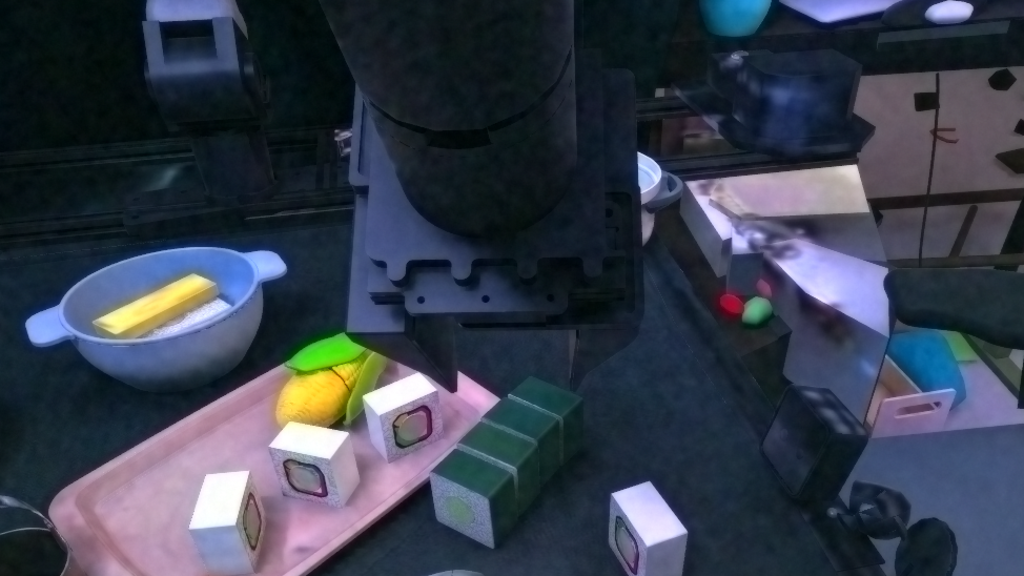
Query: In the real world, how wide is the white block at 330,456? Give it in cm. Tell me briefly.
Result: Around 4.7cm across.
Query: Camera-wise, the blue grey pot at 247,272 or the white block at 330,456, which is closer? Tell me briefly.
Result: The white block, by the look of it.
